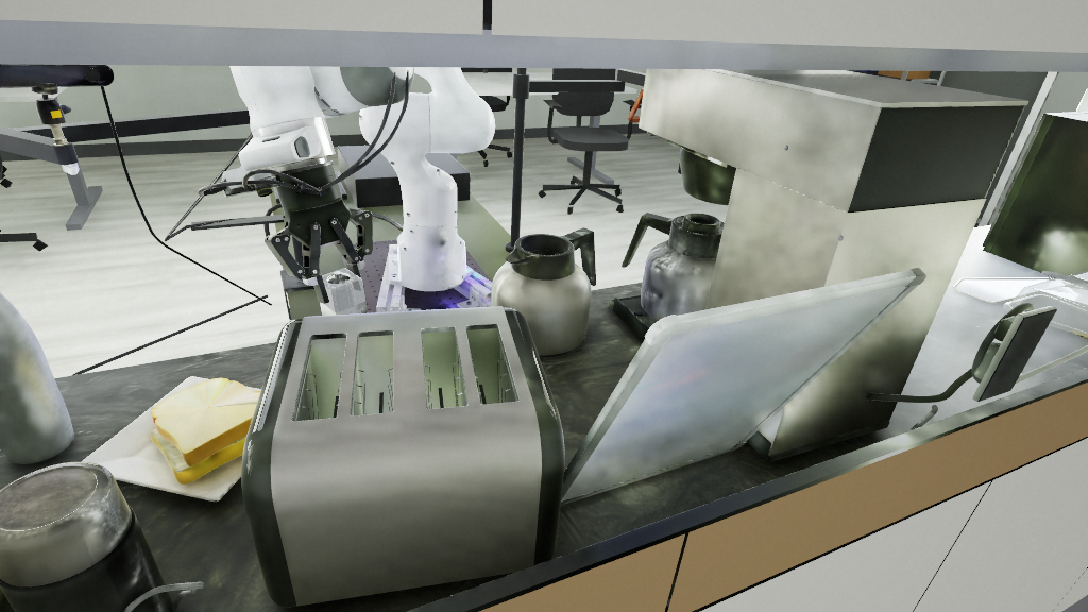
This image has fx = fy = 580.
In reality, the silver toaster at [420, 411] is 26.7 centimeters wide.
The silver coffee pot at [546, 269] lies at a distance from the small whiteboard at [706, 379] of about 42.3 centimeters.
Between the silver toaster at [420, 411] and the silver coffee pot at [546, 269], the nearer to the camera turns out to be the silver toaster.
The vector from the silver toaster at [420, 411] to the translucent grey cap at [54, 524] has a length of 26.5 centimeters.
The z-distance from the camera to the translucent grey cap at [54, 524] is 41.0 centimeters.
